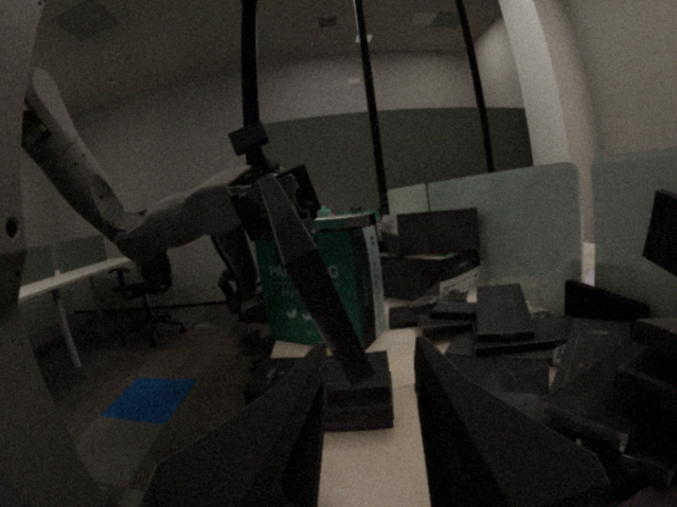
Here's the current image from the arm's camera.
**Question:** How far must the fingertips go to be at pixel (492, 360)? Tell me briefly.
**Answer:** Around 41.4 cm to pixel (492, 360).

**Question:** In gripper-forward terms, how far away is pixel (662, 240) from the tips? Tell me briefly.
**Answer:** It's 17.6 cm.

**Question:** Looking down the gripper's axis, how far ahead of the tips is pixel (282, 221)? Tell me briefly.
**Answer:** 8.4 cm forward.

**Question:** In the tool frame, what's the up/down move from the current aim to pixel (282, 221)? Tell me briefly.
**Answer:** Moving 1.8 cm up aligns it.

